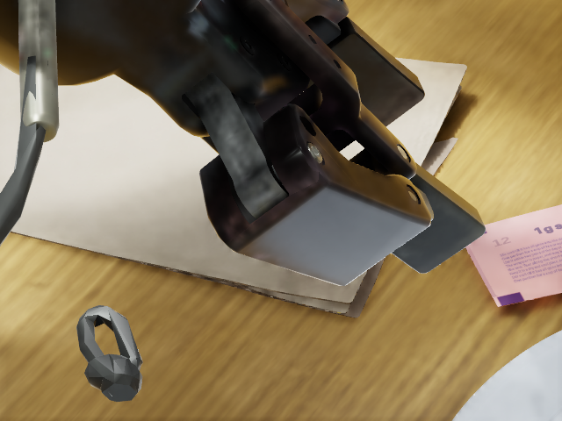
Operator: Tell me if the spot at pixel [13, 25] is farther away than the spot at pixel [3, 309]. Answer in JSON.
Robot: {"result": false}
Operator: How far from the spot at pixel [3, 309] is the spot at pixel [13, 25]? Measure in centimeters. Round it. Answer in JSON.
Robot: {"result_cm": 19}
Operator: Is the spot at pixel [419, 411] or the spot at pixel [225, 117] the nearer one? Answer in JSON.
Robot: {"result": "spot at pixel [225, 117]"}
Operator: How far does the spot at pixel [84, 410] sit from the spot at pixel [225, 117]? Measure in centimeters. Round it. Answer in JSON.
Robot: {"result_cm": 15}
